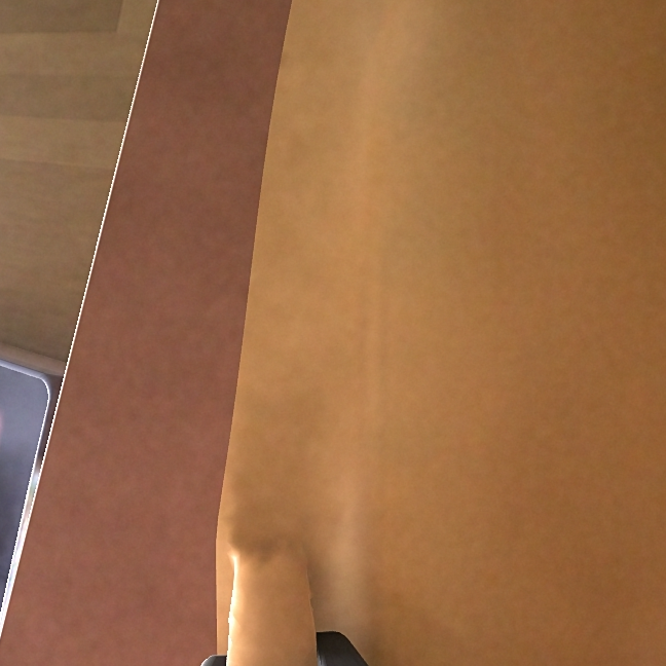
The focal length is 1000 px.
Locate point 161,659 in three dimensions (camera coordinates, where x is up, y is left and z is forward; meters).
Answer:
(-0.132, 0.069, 0.394)

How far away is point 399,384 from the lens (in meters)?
0.106

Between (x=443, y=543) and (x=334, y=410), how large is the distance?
0.061 feet

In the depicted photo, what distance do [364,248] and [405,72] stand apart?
0.018 meters

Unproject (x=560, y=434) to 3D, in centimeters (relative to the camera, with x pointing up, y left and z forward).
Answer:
(-1.0, -2.2, 9.9)

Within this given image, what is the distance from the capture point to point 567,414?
99 millimetres

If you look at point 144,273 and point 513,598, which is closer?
point 513,598

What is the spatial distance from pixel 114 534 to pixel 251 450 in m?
0.324

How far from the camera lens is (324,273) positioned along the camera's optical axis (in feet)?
0.362

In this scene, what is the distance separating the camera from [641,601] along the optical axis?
96 mm

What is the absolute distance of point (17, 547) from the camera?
1.253 metres

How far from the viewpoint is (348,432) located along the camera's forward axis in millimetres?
109

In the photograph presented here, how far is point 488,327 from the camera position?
102 mm

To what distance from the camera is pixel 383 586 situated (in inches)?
4.21

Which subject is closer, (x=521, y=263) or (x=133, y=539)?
(x=521, y=263)

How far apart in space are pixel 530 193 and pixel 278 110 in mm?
31

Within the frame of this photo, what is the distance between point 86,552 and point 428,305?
0.354m

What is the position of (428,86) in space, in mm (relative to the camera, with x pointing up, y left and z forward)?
(25, -10, 105)

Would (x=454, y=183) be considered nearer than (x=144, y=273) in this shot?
Yes

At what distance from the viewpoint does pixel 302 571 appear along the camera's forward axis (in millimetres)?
107

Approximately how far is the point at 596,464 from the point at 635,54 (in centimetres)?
3.8
